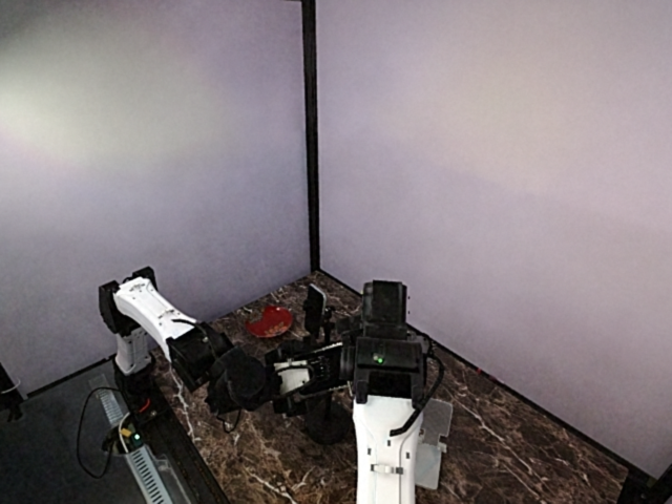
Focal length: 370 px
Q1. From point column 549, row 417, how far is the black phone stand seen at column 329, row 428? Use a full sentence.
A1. Going straight from point column 549, row 417 to the black phone stand seen at column 329, row 428 covers 0.587 meters.

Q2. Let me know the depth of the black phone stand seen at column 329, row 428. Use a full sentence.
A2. The distance between the lens and the black phone stand seen at column 329, row 428 is 0.905 meters.

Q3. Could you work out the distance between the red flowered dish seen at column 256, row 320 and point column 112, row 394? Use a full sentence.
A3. Measured in 3D, the distance from the red flowered dish seen at column 256, row 320 to point column 112, row 394 is 0.446 meters.

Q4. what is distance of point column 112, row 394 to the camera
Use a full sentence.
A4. The z-distance from the camera to point column 112, row 394 is 1.003 meters.

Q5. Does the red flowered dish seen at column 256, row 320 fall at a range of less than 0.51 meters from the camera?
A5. Nope

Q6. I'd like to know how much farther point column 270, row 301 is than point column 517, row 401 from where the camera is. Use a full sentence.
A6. Taking point column 517, row 401 as the reference, point column 270, row 301 is farther away by 0.357 meters.

